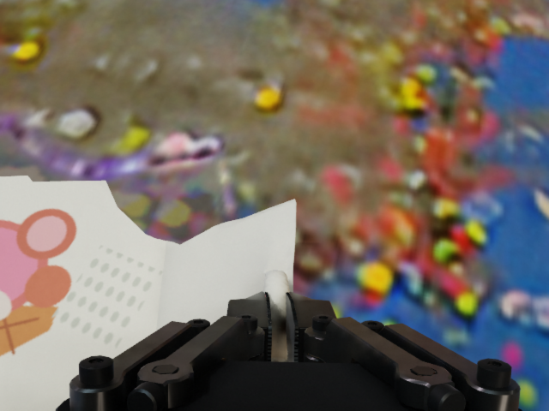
depth of the surface at (51, 387)
Measure in inches. Roughly is fine. approx. 10 in
Is the surface at (9, 173) less than 6 in out from the lens? (yes/no) no
Depth of the surface at (218, 265) from the viewer in inches? Roughly is fine. approx. 11 in
So how far is the surface at (51, 387) from the surface at (159, 197) in inches? Roughly is fine. approx. 4 in
Which is more close to camera, the surface at (159, 197) or the surface at (528, 368)? the surface at (528, 368)
What's the range from the camera to the surface at (185, 95) in inches? Roughly is fine. approx. 14 in
What depth does the camera see the surface at (337, 276) at in inches? Roughly is fine. approx. 12 in
